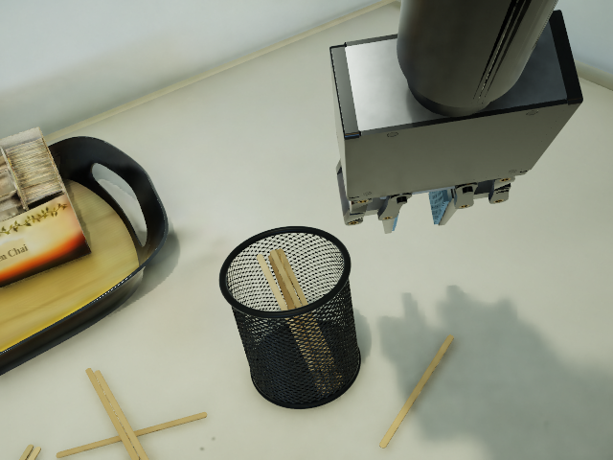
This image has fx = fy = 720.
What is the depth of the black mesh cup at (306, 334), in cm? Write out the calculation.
Physical size ≈ 13.1 cm
Edges: (270, 229), (330, 402)
Size in the image = √((330 - 270)² + (402 - 229)²) = 183 px
Depth = focal length × physical size / size in the image = 720 × 13.1 / 183 = 51.5 cm
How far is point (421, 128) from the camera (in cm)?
28.0
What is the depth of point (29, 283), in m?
0.67
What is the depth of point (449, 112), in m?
0.27
